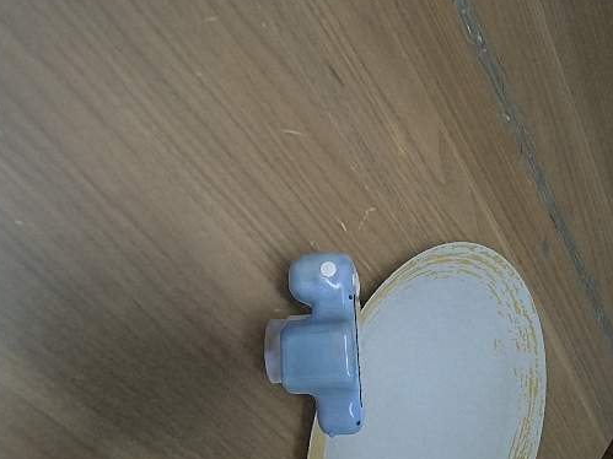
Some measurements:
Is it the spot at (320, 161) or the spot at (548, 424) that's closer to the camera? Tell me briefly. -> The spot at (320, 161).
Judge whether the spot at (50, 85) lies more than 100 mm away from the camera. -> yes
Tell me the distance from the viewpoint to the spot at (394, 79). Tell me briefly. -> Somewhere near 310 mm.
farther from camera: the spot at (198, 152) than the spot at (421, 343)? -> no
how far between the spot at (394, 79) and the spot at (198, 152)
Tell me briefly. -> It comes to 148 mm.
